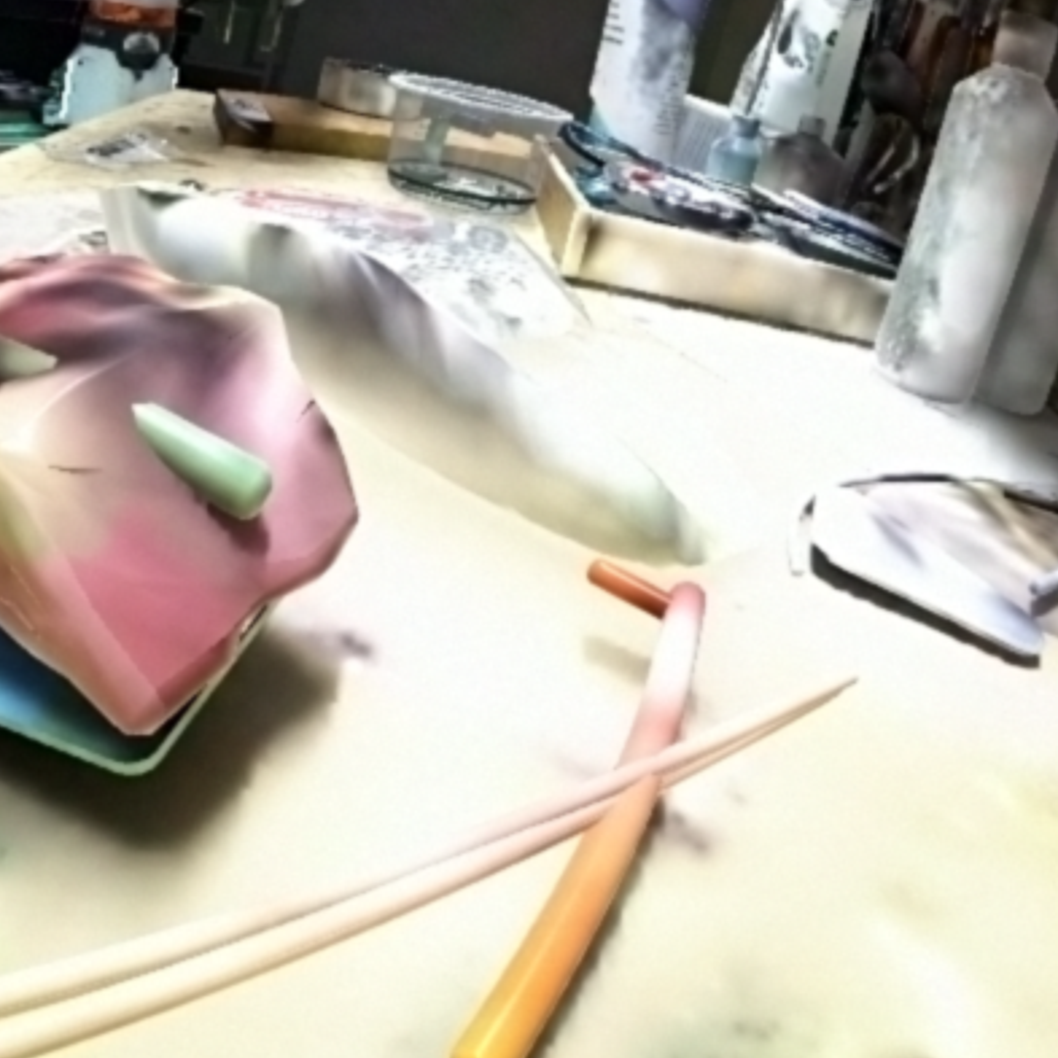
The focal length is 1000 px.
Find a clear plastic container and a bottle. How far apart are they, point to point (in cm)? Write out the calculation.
Clear plastic container: pixel (445, 130), depth ≈ 54.7 cm
Bottle: pixel (927, 343), depth ≈ 44.4 cm
Difference in the image plane ≈ 27.7 cm
Depth difference = 54.7 - 44.4 = 10.3 cm
Straight-line distance = sqrt(difference in the image plane^2 + depth difference^2) = sqrt(27.7^2 + 10.3^2) = 29.6 cm
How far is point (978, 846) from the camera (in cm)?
17.4
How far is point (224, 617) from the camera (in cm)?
12.9
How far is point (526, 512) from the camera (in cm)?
23.6
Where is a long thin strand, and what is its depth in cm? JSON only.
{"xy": [308, 919], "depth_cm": 9.9}
